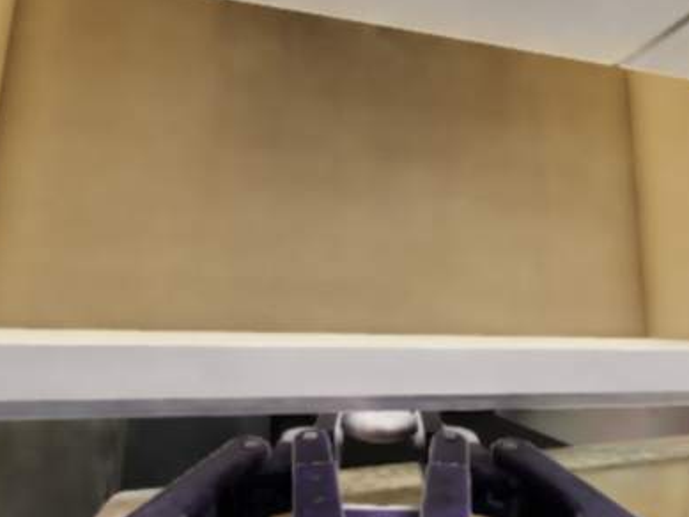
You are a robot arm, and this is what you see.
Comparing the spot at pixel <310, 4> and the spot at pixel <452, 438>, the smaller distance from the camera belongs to the spot at pixel <310, 4>.
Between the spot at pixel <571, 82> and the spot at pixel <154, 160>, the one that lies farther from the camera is the spot at pixel <571, 82>.
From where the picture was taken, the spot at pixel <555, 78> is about 11 in away.
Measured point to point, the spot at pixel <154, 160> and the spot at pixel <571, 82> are 9 in apart.
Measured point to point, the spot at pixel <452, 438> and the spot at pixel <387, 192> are 5 in apart.
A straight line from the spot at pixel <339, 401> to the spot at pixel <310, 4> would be 4 in long.
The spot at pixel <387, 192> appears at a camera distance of 10 in.
